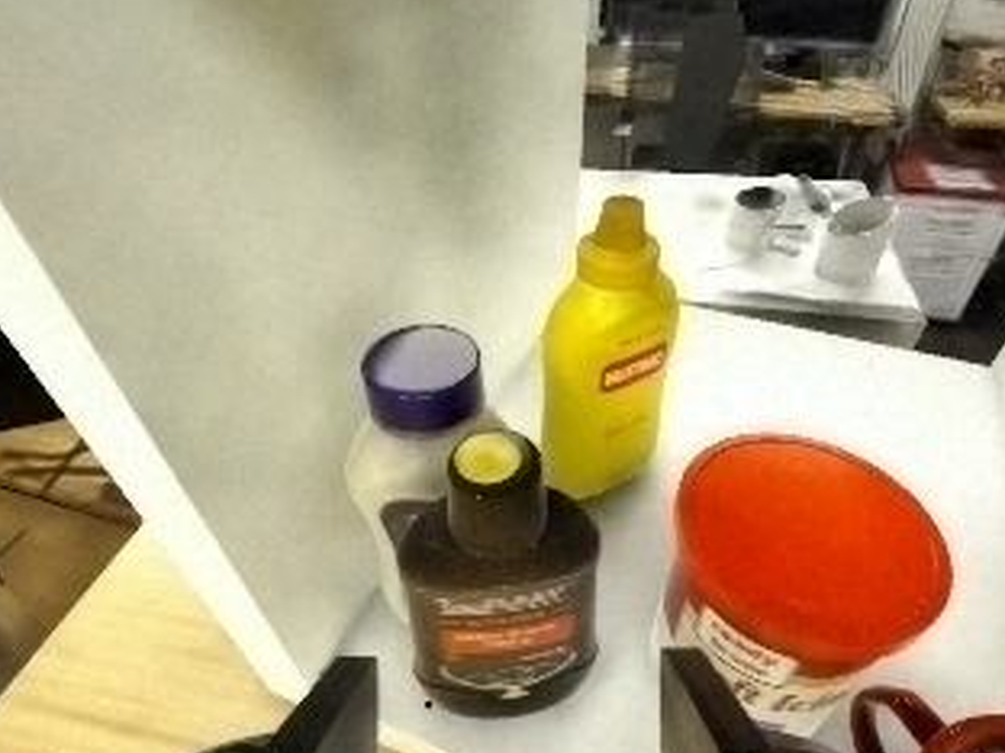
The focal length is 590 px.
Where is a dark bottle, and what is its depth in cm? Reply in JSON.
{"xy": [465, 622], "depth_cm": 20.8}
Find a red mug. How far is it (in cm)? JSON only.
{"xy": [993, 735], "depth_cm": 19.1}
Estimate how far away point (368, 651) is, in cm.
28.8
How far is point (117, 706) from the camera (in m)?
0.307
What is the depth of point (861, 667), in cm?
19.6
